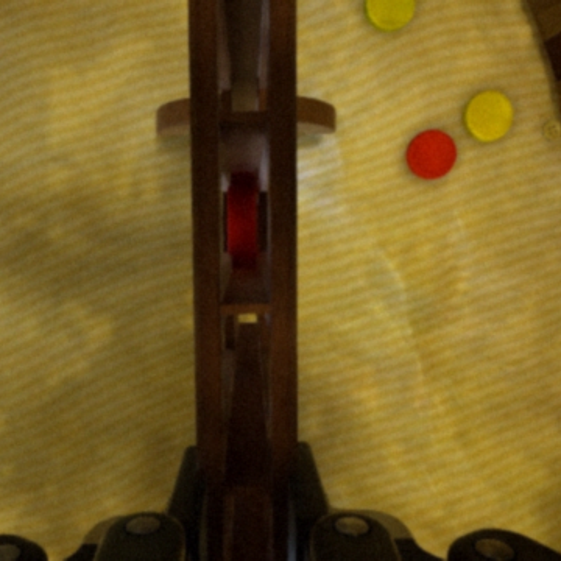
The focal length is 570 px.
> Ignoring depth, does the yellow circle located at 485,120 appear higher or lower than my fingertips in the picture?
higher
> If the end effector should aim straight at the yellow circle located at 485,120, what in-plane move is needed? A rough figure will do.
16 cm right, 13 cm up
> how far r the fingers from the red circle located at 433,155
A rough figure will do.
30 cm
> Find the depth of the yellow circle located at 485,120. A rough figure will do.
37 cm
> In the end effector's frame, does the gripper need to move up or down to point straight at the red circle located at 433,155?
up
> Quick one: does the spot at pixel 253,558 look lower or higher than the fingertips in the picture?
lower
